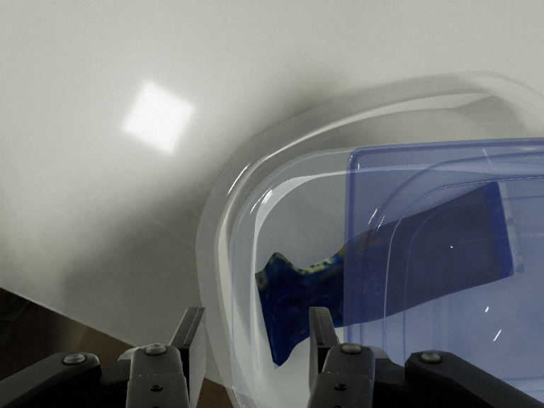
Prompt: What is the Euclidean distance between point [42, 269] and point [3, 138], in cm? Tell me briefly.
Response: roughly 5.9 cm

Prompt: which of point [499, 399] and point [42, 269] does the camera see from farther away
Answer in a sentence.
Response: I think point [42, 269].

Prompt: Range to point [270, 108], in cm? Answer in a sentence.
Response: That's 26.2 cm.

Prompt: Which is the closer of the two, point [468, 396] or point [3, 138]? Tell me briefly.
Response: Point [468, 396], it seems.

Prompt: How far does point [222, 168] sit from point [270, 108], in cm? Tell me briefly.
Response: Around 3.5 cm.

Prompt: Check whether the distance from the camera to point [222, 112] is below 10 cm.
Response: no

